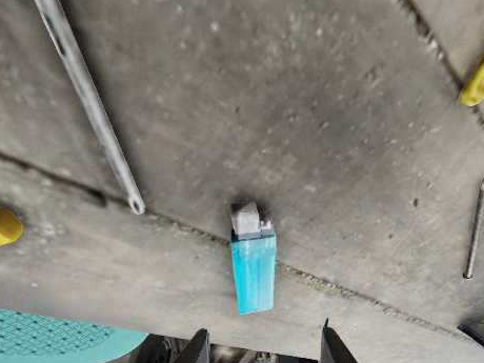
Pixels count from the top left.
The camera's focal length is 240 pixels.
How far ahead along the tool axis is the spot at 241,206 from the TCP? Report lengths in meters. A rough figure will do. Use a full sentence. Along the gripper's pointing direction, the spot at 241,206 lies ahead of the fingertips by 0.04 meters.
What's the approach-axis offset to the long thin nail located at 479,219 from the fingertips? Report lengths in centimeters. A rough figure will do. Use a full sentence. Depth-wise, along the approach, the long thin nail located at 479,219 lies in front of the fingers by 9 centimeters.
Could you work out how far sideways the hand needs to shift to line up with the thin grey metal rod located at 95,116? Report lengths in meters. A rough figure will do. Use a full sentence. The side offset from the fingertips to the thin grey metal rod located at 95,116 works out to 0.06 meters to the left.
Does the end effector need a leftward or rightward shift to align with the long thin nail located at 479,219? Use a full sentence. From the hand's current position, the long thin nail located at 479,219 is to the right.
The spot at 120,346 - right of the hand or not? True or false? false
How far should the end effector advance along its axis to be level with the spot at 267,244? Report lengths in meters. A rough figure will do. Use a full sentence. Looking down the gripper's axis, the fingertips are behind the spot at 267,244 by 0.04 meters.
